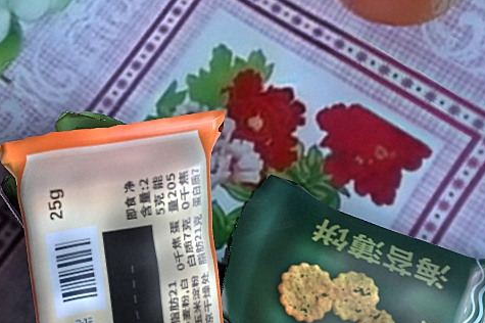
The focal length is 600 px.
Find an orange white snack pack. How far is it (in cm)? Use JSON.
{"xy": [132, 292], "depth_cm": 17.9}
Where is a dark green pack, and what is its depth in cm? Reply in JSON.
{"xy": [272, 279], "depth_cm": 21.0}
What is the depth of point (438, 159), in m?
0.223
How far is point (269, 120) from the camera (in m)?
0.232
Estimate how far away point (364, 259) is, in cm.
20.8
